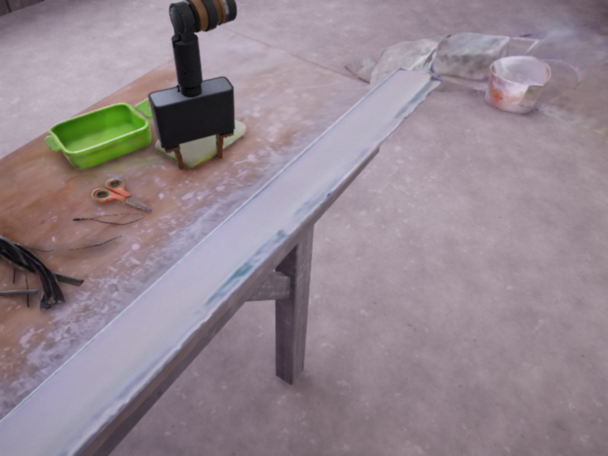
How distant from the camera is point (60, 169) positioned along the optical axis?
1.020 meters

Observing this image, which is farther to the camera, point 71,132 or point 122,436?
point 71,132

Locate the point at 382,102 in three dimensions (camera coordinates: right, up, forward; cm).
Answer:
(16.7, 26.7, 113.9)

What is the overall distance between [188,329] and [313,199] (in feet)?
1.043

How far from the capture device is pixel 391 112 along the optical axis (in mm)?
1117

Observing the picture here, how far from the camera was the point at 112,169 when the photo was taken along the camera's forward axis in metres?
1.026

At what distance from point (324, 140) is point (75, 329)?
1.813ft

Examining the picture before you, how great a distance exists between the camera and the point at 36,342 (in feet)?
2.521

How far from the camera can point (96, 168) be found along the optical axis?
3.370ft

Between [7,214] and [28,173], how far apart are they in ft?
0.349

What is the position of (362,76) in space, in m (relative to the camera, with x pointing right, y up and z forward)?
(0.307, 0.789, 2.787)

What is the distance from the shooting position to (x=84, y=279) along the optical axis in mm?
847

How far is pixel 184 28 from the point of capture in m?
0.821

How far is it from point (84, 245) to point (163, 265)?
0.470 feet

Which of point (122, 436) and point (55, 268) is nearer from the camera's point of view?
point (122, 436)

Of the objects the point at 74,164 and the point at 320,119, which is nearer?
the point at 74,164

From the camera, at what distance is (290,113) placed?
1171 mm
